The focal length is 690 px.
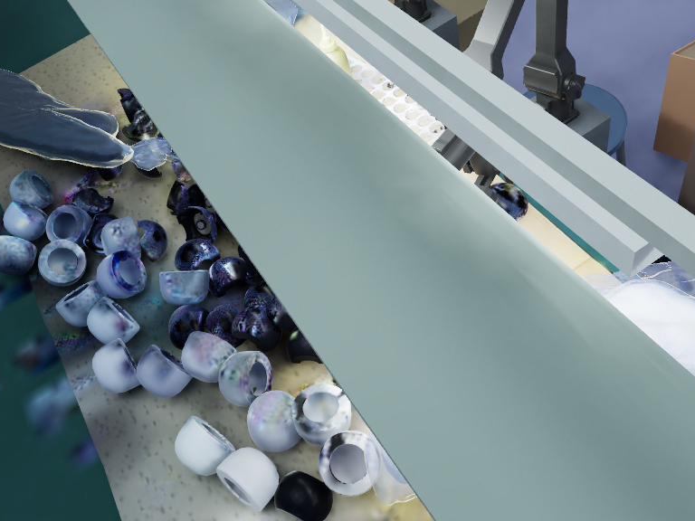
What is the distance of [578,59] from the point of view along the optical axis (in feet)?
8.014

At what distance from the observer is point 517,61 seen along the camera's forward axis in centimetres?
250.6

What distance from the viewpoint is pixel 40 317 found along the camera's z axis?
1304 millimetres

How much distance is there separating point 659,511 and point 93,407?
0.935 metres

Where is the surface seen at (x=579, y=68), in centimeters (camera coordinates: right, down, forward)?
(79.9, -66.3, 241.6)

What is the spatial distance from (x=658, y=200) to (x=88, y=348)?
1.021m

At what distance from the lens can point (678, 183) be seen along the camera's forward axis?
205.2 cm

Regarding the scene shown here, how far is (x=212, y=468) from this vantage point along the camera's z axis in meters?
0.996

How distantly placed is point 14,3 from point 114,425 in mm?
1540

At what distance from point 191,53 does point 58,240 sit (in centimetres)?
56.4

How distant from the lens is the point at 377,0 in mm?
721

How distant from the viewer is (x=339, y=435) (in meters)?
0.949

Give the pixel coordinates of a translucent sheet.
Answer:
(72,138)

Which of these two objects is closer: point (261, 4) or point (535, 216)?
point (261, 4)

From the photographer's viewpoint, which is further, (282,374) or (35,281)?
(35,281)

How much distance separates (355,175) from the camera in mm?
722

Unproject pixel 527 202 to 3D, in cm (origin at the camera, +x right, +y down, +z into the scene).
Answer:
(30.7, -10.0, 119.6)

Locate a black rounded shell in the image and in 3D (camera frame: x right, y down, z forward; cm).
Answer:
(294, 489), at (-7.3, 31.7, 95.5)

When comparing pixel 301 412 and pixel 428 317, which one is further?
pixel 301 412
